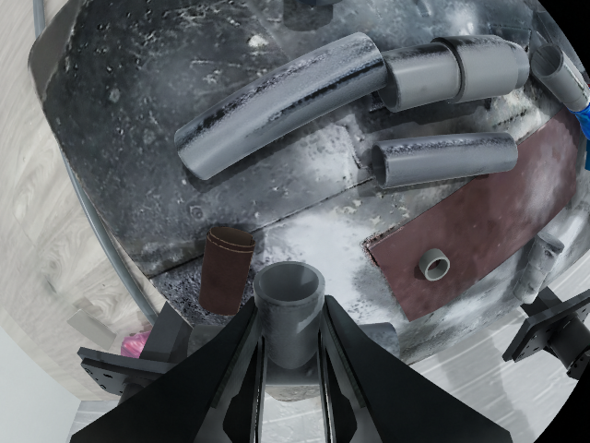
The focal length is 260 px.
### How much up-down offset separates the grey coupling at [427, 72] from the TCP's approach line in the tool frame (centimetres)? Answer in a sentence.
Looking through the wrist camera, the vertical separation between the gripper's forward line and the grey coupling at [427, 72] is 9.3 cm up.

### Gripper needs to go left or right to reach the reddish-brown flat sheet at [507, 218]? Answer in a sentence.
From the hand's current position, the reddish-brown flat sheet at [507, 218] is to the right.

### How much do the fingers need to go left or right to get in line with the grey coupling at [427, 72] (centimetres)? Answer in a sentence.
The lateral shift required before the jaws line up with the grey coupling at [427, 72] is 6.5 cm to the right.

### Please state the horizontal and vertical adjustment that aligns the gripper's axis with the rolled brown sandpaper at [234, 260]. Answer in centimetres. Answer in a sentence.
The alignment correction needed for the rolled brown sandpaper at [234, 260] in the gripper's frame is 3.4 cm to the left and 1.7 cm down.

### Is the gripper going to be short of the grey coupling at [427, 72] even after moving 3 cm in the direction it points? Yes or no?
Yes.

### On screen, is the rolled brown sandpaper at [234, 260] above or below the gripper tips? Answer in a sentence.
The rolled brown sandpaper at [234, 260] appears above the gripper tips in the shot.

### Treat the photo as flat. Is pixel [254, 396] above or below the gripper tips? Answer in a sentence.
In the photo, pixel [254, 396] is below the gripper tips.

